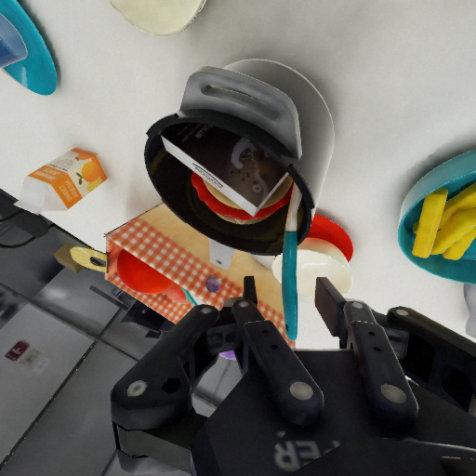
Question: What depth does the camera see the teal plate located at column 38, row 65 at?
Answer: approx. 25.1cm

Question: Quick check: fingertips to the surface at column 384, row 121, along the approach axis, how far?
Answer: approx. 2.1cm

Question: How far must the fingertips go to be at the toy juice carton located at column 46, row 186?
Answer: approx. 28.8cm

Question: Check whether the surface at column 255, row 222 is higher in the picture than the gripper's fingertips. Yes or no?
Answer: yes

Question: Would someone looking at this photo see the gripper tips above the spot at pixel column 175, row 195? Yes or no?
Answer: no

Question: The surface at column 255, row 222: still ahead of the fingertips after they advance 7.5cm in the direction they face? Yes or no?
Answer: no

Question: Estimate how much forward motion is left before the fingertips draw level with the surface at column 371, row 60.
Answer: approx. 0.8cm

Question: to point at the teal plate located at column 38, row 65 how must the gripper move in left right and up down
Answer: left 23.8cm / up 18.6cm

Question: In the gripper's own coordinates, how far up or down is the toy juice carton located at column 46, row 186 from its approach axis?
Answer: up 6.5cm

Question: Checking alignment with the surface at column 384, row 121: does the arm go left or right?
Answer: right

